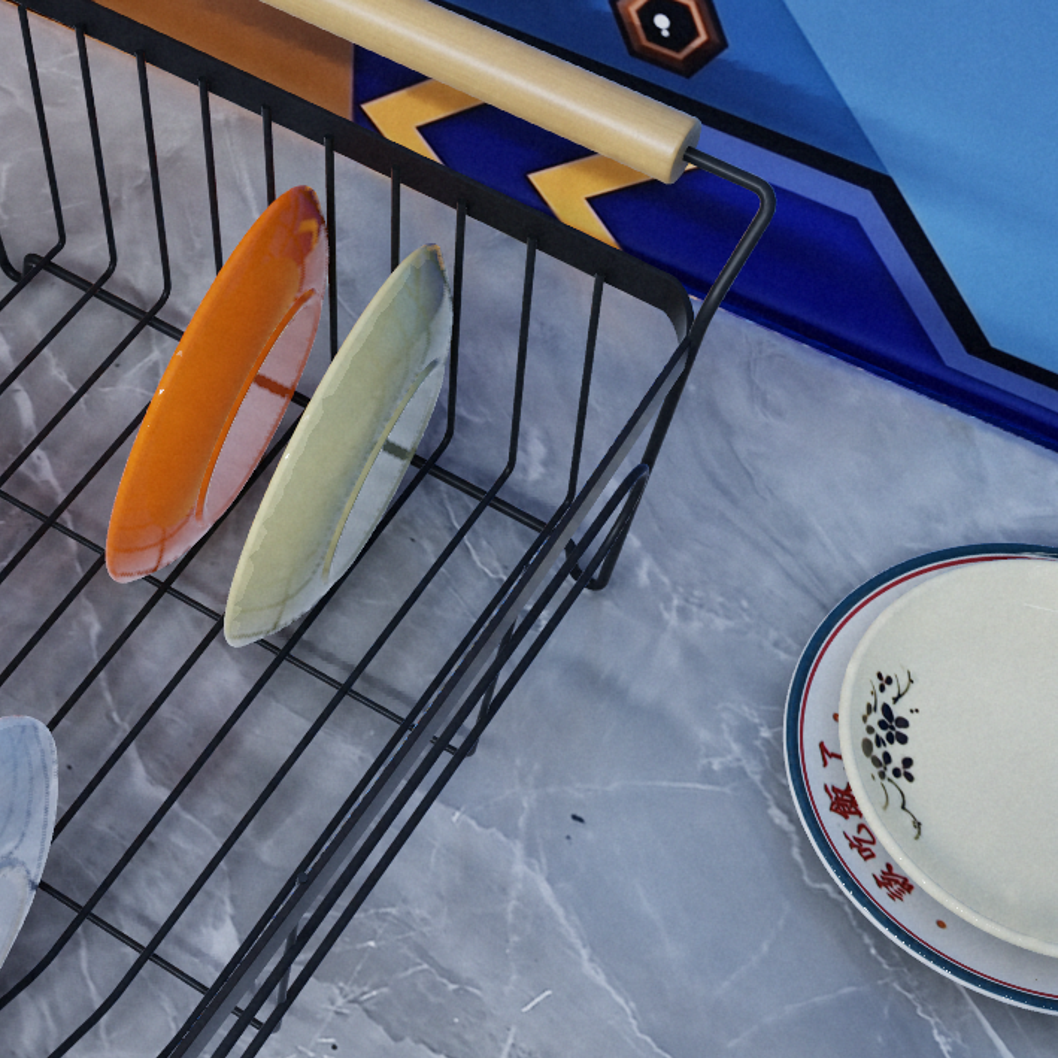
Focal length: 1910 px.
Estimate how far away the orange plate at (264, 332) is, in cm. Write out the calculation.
Actual size ≈ 14.3 cm
Opposite edges: (130, 581), (319, 203)
Apparent size = √((319 - 130)² + (581 - 203)²) = 423 px
Depth = focal length × actual size / apparent size = 1910 × 14.3 / 423 = 64.6 cm
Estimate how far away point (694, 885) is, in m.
0.65
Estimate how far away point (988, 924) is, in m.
0.61
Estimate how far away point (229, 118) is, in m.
0.86
